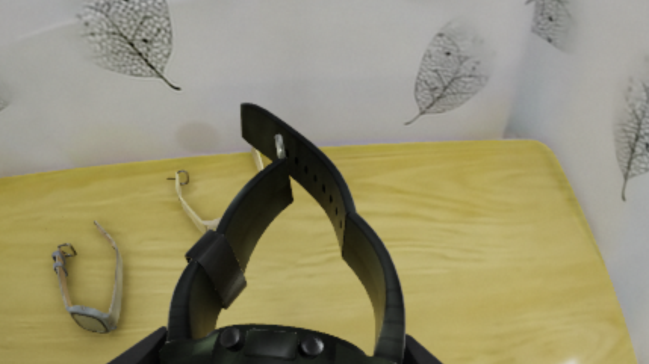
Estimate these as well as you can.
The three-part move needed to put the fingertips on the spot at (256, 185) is 0.011 m left, 0.028 m up and 0.044 m forward.
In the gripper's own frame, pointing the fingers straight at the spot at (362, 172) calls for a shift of 0.062 m right and 0.058 m down.
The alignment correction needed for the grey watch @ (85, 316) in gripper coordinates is 0.154 m left and 0.117 m down.
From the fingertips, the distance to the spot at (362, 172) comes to 0.304 m.
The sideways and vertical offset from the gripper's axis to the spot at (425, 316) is 0.104 m right and 0.130 m down.
